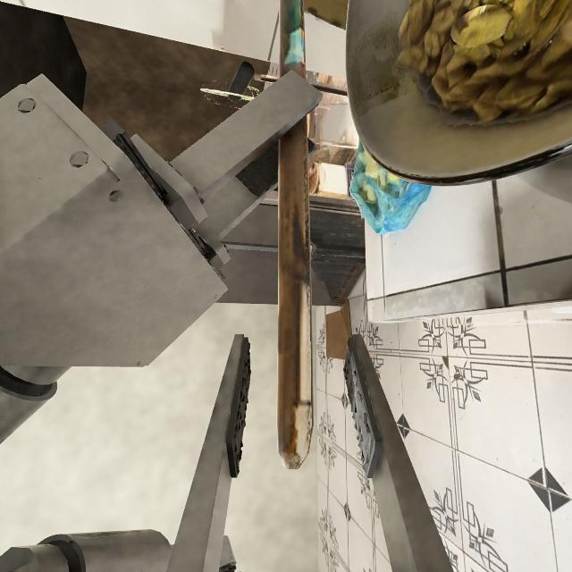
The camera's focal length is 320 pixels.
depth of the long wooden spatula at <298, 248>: 0.160 m
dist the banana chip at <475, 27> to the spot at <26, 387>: 0.444 m
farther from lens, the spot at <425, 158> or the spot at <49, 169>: the spot at <425, 158>
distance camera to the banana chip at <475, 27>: 0.302 m
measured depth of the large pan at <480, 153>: 0.264 m
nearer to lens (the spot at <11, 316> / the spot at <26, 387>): the spot at <11, 316>
